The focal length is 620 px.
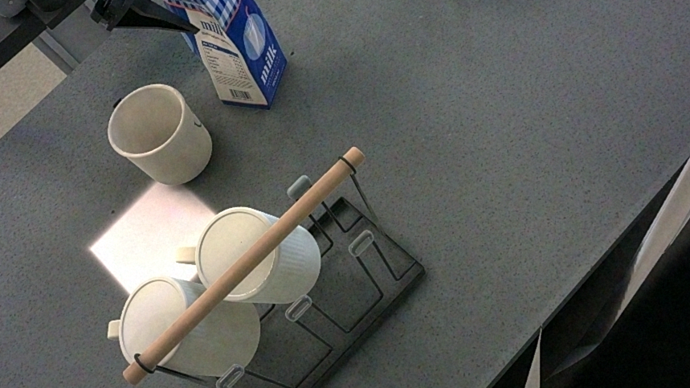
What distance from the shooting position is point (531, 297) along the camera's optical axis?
1.969 ft

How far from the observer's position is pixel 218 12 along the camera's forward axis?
2.029 ft

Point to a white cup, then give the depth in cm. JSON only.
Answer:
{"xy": [145, 127], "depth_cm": 75.3}

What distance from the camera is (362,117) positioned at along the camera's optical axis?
0.730 m

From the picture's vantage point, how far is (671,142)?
632 millimetres

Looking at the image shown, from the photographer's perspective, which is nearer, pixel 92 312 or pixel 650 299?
pixel 92 312

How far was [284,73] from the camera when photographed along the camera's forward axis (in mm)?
785

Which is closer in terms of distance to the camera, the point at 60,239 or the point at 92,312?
the point at 92,312

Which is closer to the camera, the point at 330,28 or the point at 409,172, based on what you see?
the point at 409,172

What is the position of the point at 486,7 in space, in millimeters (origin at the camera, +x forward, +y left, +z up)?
(756, -174, 229)

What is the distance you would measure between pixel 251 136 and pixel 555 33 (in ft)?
1.249

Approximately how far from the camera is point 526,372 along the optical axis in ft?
4.494

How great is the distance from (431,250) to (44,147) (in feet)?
1.783

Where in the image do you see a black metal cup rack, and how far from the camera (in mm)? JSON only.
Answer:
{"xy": [153, 358], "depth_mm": 469}

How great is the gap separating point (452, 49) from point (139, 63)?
0.431m

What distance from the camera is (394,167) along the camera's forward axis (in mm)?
693

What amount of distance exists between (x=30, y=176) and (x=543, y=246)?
0.650 metres

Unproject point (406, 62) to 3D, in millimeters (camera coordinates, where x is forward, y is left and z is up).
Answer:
(749, -75, 161)

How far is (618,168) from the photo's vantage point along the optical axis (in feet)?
2.080
